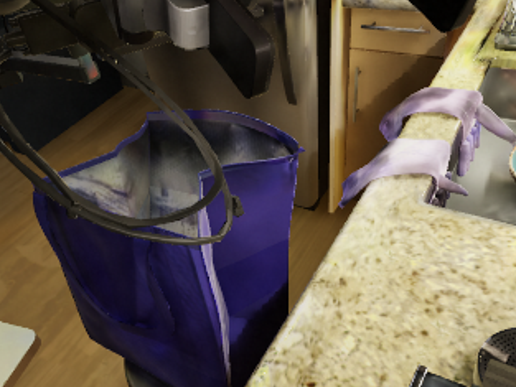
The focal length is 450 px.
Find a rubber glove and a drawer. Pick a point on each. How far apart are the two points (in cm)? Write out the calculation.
Rubber glove: at (460, 102), depth ≈ 85.2 cm
Drawer: at (379, 37), depth ≈ 139.3 cm
Offset across the image ≈ 39.1 cm
Depth offset = 139.3 - 85.2 = 54.1 cm
Straight-line distance = sqrt(offset across the image^2 + depth offset^2) = sqrt(39.1^2 + 54.1^2) = 66.8 cm
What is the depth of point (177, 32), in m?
0.152
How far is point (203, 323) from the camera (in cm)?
58.5
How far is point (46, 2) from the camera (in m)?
0.187
